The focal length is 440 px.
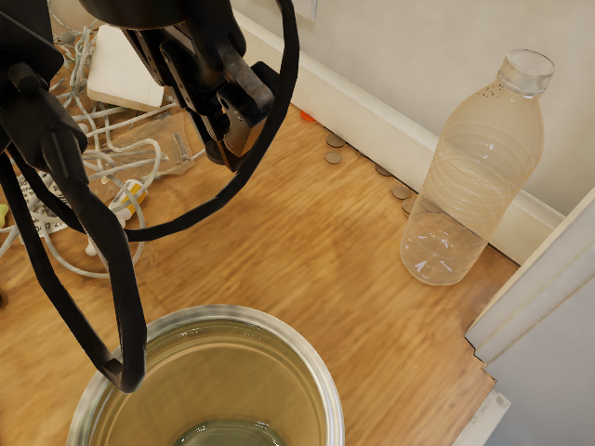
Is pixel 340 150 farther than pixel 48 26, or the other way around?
pixel 340 150

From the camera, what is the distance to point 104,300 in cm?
33.8

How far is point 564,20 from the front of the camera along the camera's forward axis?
11.44 inches

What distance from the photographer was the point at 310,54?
47.3 cm

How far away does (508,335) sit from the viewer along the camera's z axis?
30.3 centimetres

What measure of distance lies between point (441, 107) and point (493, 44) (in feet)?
0.234

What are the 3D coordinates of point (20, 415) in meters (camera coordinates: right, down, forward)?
(-0.179, 0.125, 0.284)

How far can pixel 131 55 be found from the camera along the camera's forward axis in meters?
0.449

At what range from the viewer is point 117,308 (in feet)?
0.292

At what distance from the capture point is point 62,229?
37.3cm

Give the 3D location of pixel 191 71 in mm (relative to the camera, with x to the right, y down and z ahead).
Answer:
(-53, -75, 217)

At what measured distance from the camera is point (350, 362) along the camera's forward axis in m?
0.326

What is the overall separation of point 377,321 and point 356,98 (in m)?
0.221

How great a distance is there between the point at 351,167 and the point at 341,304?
0.521 ft

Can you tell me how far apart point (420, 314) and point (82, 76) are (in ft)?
1.376

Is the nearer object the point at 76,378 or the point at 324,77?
the point at 76,378

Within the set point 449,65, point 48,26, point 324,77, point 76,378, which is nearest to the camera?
point 48,26

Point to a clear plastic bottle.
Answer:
(496,122)
